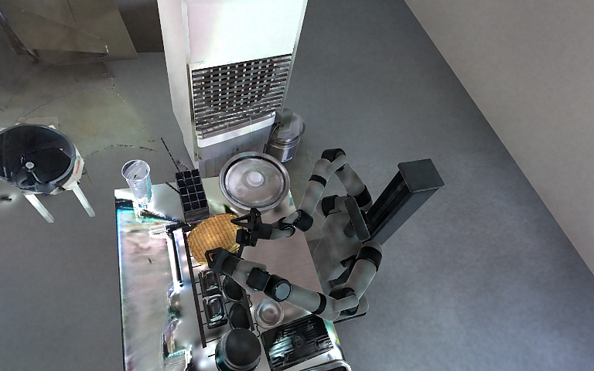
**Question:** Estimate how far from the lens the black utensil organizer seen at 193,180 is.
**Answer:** 1.41 meters

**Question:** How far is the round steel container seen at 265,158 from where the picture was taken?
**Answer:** 1.50 meters

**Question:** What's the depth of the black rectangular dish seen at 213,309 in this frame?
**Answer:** 1.14 meters

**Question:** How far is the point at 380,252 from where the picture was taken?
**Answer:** 1.32 meters

